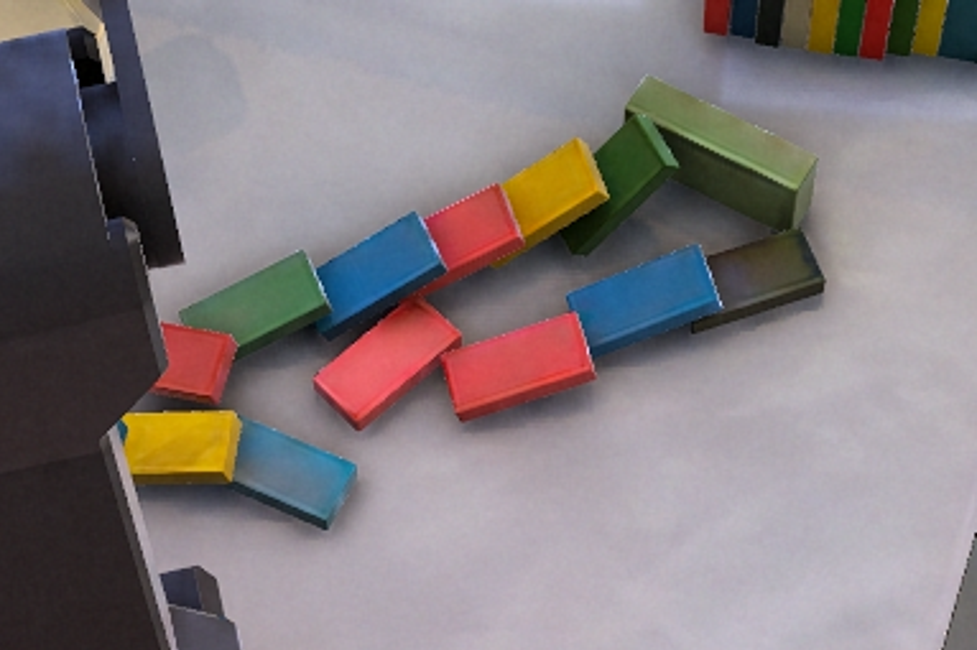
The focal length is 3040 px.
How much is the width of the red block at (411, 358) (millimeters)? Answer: 23 mm
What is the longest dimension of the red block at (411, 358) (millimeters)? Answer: 45 mm
